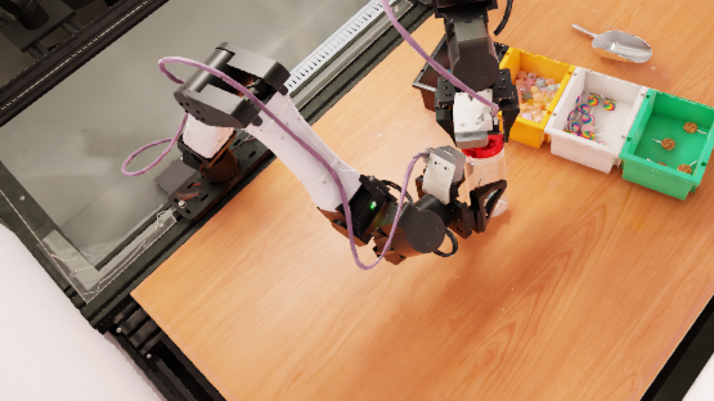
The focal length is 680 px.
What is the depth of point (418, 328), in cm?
100.6
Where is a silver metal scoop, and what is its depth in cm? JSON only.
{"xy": [620, 41], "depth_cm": 123.1}
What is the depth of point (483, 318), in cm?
100.2
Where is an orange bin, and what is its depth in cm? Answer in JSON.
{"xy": [511, 58], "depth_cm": 117.8}
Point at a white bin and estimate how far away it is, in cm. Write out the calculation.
Pixel: (619, 127)
Edge pixels: (557, 104), (629, 131)
Size in pixels = √((629 - 557)² + (131 - 104)²) = 77 px
True size ≈ 12.0 cm
Depth = focal length × true size / size in pixels = 680 × 12.0 / 77 = 106.0 cm
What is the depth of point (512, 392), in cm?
93.8
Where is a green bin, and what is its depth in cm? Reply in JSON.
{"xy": [652, 122], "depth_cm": 114.1}
